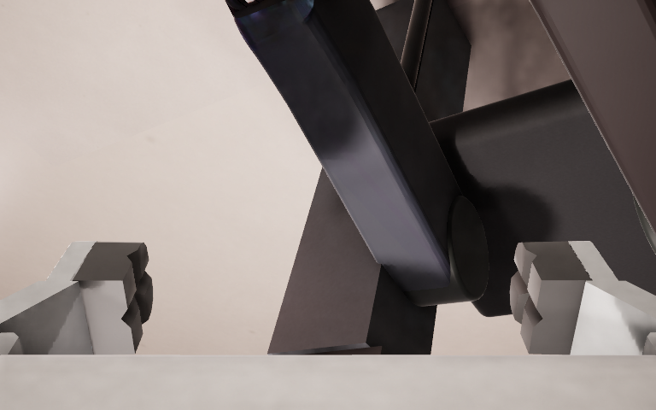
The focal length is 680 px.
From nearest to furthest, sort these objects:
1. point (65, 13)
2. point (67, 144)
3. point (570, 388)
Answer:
point (570, 388) < point (65, 13) < point (67, 144)

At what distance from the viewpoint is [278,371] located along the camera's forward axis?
90 millimetres

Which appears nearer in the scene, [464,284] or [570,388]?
[570,388]

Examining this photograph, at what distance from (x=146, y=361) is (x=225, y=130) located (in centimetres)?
148.8

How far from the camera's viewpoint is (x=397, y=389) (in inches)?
3.42

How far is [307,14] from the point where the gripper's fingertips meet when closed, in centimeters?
46.8

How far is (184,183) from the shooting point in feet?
5.728

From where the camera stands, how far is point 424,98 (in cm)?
100.1

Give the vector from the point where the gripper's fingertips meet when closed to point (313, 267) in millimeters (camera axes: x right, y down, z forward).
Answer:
(-20, 67, 714)

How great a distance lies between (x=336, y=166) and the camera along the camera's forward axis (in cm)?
70.1

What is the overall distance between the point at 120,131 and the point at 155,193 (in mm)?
232

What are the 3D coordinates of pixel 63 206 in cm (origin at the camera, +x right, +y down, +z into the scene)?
(-76.7, 0.4, 196.0)

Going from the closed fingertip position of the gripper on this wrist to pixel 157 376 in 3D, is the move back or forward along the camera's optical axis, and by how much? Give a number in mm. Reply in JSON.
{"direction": "back", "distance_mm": 58}

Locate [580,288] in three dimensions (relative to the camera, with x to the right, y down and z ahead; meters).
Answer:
(0.047, 0.016, 0.127)

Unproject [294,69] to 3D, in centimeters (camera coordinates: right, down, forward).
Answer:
(-3.1, -12.5, 62.3)

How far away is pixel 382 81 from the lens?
0.680 m

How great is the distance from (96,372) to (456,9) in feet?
3.859

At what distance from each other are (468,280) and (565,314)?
68.9 centimetres

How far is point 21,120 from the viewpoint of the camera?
66.38 inches

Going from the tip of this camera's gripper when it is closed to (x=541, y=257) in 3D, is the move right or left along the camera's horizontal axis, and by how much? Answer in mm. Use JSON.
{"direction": "right", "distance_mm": 41}

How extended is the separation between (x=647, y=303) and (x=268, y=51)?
53.2 cm

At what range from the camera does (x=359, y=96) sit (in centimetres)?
63.5

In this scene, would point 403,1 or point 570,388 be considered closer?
point 570,388

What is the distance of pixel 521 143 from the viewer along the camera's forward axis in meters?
0.779

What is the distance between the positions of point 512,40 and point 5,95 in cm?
118.1

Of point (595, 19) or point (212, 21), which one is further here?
point (212, 21)

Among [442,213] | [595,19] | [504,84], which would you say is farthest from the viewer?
[504,84]
